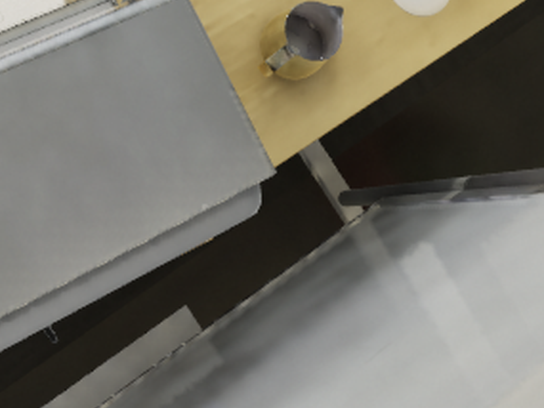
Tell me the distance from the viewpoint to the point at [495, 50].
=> Approximately 1.98 metres.
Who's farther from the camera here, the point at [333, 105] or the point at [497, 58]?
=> The point at [497, 58] lies farther out.
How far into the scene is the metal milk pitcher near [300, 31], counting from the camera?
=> 1.08 metres, roughly.
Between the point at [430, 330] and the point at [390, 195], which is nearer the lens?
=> The point at [430, 330] sits closer.
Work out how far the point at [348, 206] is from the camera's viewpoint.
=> Its depth is about 1.76 metres.
